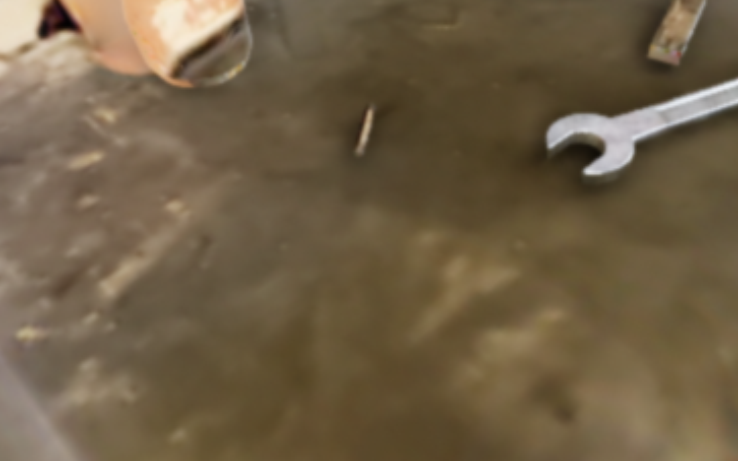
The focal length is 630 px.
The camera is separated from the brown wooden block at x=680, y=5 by 31.1 centimeters.
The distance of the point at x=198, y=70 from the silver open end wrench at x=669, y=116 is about 20.7 centimeters.
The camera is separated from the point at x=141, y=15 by 28.9 centimeters.
